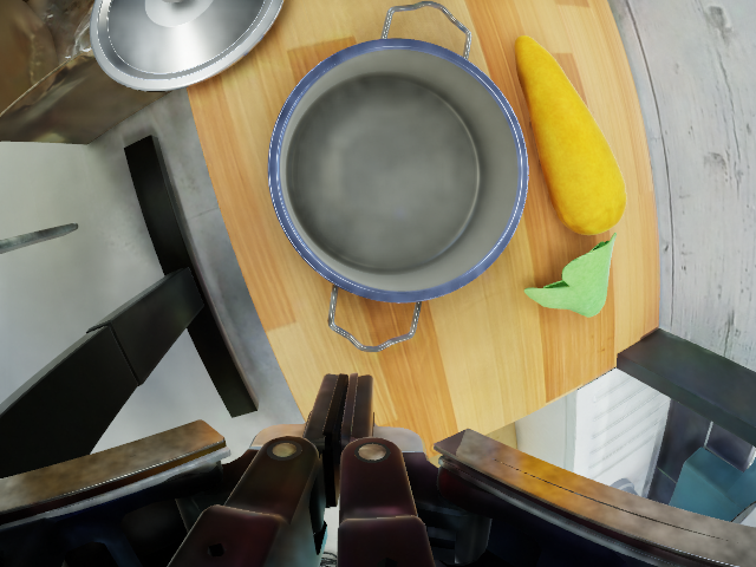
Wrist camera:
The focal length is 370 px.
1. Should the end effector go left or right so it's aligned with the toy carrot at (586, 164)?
Right
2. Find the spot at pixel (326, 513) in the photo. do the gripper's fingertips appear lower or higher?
Higher
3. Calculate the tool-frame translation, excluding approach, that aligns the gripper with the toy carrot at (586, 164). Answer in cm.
10.1 centimetres to the right / 8.2 centimetres up
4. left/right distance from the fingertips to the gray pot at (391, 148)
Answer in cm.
1.5 centimetres to the right
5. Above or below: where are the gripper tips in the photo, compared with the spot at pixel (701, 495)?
Above
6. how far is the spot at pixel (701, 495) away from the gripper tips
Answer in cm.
29.9 centimetres
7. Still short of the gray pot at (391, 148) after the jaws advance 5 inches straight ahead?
No
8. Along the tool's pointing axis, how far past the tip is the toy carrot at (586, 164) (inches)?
1.8 inches
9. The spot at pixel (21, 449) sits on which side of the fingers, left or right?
Left
